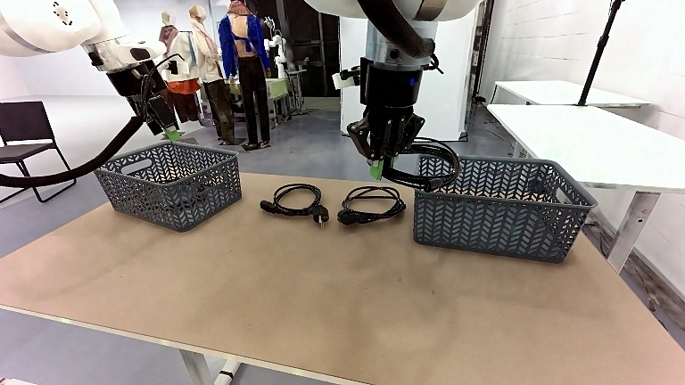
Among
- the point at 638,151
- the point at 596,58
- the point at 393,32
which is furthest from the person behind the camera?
the point at 596,58

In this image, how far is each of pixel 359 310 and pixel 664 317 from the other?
6.403 feet

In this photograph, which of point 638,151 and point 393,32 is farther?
point 638,151

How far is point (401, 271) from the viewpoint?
1.790 feet

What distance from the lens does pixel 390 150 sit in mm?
483

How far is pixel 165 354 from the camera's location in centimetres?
137.3

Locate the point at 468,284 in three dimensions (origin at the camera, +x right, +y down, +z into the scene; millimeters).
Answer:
(221, 162, 511)

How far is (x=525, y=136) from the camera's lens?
125.0cm

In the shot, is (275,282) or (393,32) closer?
(393,32)

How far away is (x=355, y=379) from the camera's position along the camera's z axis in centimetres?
37.2

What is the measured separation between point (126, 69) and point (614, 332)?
950 mm

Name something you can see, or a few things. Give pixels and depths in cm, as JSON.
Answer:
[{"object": "black coiled cable", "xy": [454, 160], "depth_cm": 50.8}, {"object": "grey plastic basket", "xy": [471, 225], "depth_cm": 56.0}, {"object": "desk", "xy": [600, 154], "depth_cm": 103.6}]

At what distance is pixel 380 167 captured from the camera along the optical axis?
1.522ft

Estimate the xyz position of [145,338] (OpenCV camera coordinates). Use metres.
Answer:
(-0.300, 0.223, 0.445)

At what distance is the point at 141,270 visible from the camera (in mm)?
567

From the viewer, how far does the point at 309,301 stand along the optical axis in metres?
0.487

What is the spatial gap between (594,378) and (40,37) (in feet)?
3.004

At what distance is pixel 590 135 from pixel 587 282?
1.032 metres
